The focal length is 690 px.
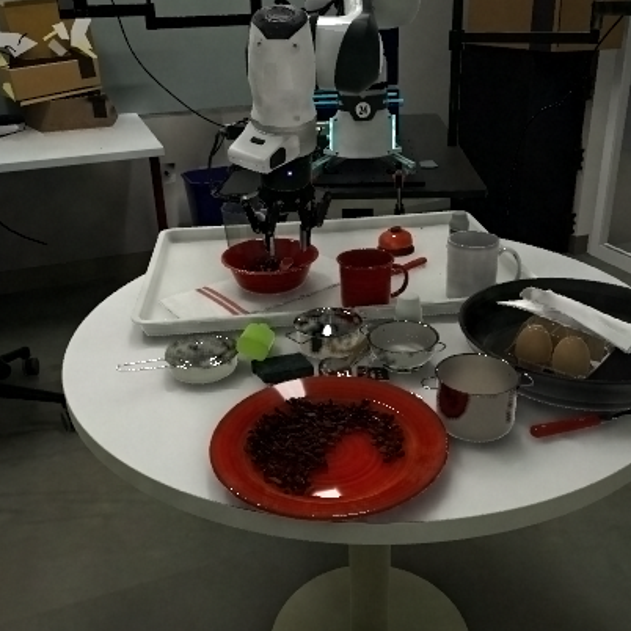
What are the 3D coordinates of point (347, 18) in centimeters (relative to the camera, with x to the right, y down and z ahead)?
(4.4, -40.3, 92.7)

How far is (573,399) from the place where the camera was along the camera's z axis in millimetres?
803

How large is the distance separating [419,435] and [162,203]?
186.4 centimetres

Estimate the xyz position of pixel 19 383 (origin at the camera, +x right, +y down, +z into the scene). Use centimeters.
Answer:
(-100.9, 23.2, 237.7)

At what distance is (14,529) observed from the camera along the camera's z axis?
1731mm

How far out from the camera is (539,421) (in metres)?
0.810

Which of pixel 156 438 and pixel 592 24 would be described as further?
pixel 592 24

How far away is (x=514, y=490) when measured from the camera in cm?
70.3

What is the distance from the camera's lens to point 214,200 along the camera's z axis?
9.776ft

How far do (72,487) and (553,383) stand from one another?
4.812 feet

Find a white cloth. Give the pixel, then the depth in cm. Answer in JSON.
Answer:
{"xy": [619, 338], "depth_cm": 79.0}

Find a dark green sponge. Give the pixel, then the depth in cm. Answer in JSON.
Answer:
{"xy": [281, 363], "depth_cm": 92.5}

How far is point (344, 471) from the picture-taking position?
735 mm

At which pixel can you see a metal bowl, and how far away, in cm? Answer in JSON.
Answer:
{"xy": [393, 346], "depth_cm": 96.7}

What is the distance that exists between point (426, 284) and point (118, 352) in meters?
0.514

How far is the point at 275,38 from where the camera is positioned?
2.716 feet

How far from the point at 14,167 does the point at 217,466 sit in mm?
1775

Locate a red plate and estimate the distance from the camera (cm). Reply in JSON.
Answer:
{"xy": [358, 479], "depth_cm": 72.4}

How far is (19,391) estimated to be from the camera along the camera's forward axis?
2.070 m

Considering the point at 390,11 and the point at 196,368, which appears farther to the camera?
the point at 390,11

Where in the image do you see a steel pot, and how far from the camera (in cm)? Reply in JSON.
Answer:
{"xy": [350, 342], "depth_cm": 96.0}

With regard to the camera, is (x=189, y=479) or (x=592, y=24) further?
(x=592, y=24)
